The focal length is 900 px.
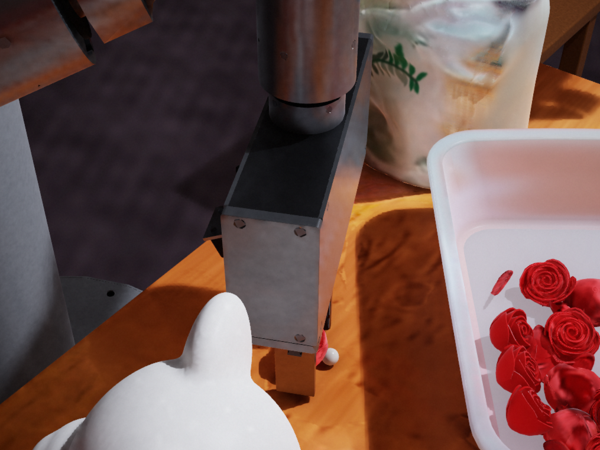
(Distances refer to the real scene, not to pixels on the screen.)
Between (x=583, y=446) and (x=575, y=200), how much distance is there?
214mm

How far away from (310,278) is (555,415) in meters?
0.201

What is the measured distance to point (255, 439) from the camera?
0.305m

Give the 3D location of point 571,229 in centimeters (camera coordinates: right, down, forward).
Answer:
(20.1, 0.3, 66.1)

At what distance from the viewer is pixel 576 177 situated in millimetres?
645

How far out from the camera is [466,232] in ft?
2.150

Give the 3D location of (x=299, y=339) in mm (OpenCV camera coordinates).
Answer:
(0, 54, 427)

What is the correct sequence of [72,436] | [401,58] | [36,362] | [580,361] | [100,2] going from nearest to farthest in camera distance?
1. [100,2]
2. [72,436]
3. [580,361]
4. [401,58]
5. [36,362]

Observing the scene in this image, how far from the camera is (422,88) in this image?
62.5 cm

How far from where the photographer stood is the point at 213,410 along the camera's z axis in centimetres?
30.4

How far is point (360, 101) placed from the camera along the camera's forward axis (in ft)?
1.561

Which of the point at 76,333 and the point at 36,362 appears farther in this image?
the point at 76,333

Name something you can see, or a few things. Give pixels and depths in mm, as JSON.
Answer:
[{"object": "red rose", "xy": [551, 284], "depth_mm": 591}]

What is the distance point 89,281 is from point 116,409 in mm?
977

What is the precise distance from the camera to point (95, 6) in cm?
30.0

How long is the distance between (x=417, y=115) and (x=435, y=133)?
0.072 feet

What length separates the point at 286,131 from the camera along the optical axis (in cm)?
42.8

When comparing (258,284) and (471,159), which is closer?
(258,284)
